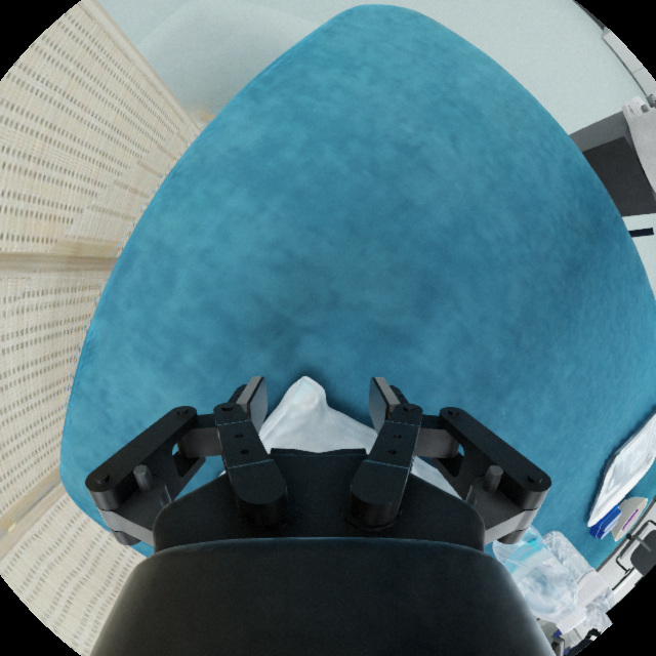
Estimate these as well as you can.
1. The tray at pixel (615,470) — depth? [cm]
25.6 centimetres.
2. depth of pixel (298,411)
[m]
0.180 metres.
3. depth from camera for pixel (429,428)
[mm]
103 millimetres.
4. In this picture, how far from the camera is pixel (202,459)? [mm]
103 millimetres.
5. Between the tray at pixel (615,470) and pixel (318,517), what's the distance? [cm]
56.9 centimetres.
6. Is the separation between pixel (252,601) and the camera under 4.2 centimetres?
Yes.
